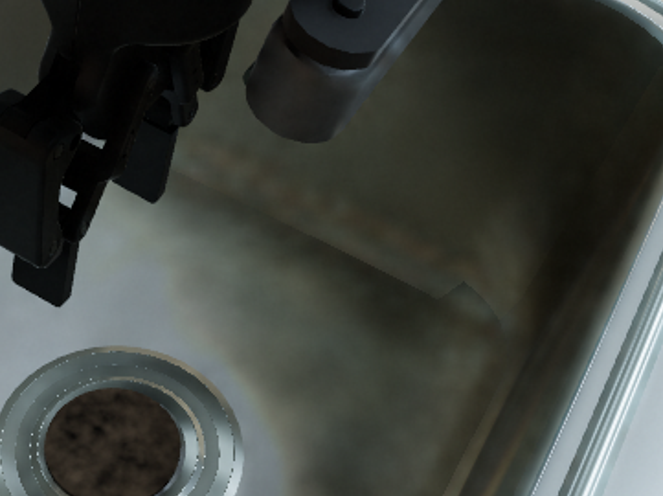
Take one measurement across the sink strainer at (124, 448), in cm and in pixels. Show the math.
Physical size ≈ 5.7 cm
Endpoints: (44, 448), (179, 448)
Size in the image = 179 − 44 = 135 px
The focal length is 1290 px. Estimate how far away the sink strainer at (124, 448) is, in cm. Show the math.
Depth = focal length × physical size / size in the image = 1290 × 5.7 / 135 = 54.5 cm
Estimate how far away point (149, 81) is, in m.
0.417
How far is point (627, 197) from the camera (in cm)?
49.6
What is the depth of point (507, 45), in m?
0.537
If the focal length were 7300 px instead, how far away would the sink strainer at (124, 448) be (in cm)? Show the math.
Depth = focal length × physical size / size in the image = 7300 × 5.7 / 135 = 308.2 cm
